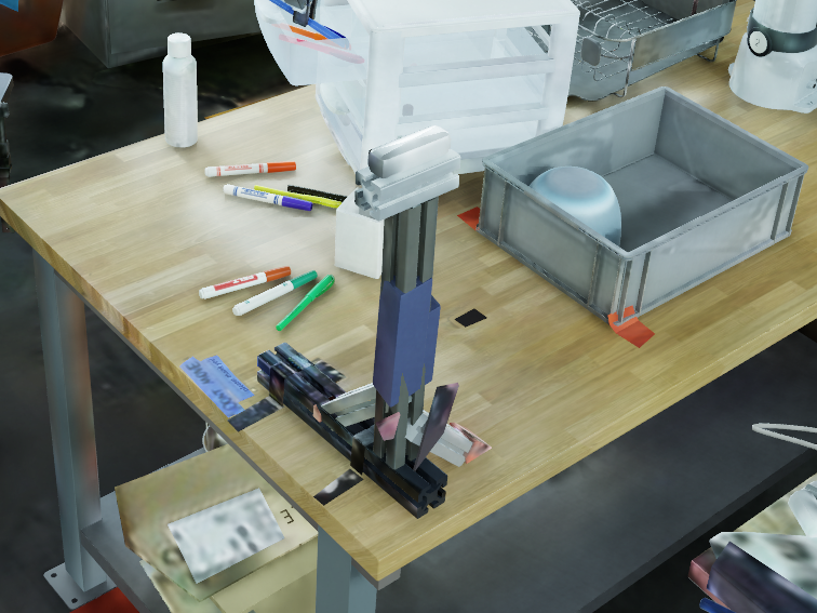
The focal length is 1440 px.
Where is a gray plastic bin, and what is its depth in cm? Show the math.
Location: (650, 155)
Opposite edges: (512, 257), (780, 150)
Apparent size = √((780 − 512)² + (257 − 150)²) = 289 px
Real size ≈ 44.3 cm
Distance from the camera = focal length × real size ÷ apparent size = 1440 × 44.3 ÷ 289 = 220.7 cm
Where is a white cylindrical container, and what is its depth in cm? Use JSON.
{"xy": [184, 89], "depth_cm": 217.8}
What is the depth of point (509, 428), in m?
1.771
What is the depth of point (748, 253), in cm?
212.3
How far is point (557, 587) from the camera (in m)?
2.353
